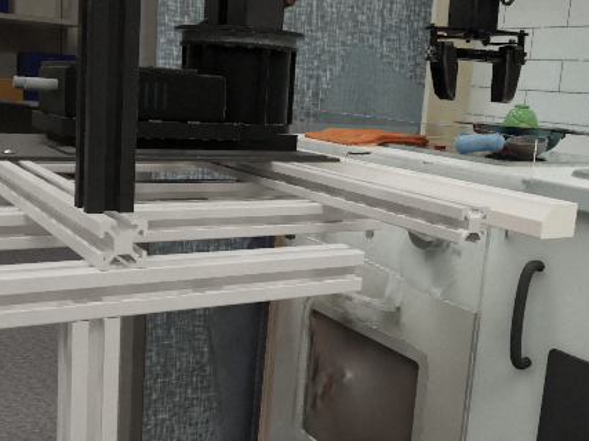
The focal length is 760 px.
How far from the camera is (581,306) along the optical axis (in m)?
0.580

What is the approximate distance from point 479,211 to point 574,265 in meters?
0.213

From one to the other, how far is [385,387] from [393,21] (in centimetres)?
56.1

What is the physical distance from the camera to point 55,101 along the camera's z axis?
529mm

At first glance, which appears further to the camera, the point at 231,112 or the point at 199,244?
the point at 199,244

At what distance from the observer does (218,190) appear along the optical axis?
57.8 centimetres

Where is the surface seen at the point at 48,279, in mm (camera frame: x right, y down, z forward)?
(-94, 22, 286)

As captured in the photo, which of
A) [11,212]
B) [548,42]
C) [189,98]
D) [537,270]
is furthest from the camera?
[548,42]

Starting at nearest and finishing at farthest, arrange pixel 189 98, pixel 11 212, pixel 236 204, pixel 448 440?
pixel 11 212, pixel 236 204, pixel 189 98, pixel 448 440

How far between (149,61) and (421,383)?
0.493m

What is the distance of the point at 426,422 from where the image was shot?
724 mm

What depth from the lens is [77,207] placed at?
316mm

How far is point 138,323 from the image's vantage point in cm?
96.7

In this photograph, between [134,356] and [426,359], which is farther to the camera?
[134,356]

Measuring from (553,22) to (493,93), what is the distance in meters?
0.265

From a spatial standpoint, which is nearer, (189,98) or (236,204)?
(236,204)

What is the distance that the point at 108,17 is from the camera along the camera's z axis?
0.295 meters

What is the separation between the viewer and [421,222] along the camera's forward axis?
42.4 cm

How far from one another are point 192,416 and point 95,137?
0.801 meters

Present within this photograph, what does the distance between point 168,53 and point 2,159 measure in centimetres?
49.8

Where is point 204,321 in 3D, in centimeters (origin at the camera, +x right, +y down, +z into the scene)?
(-12.1, 13.7, 102.2)

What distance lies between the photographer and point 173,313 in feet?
3.259

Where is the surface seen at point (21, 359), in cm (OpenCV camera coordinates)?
(-66.5, 33.8, 182.5)
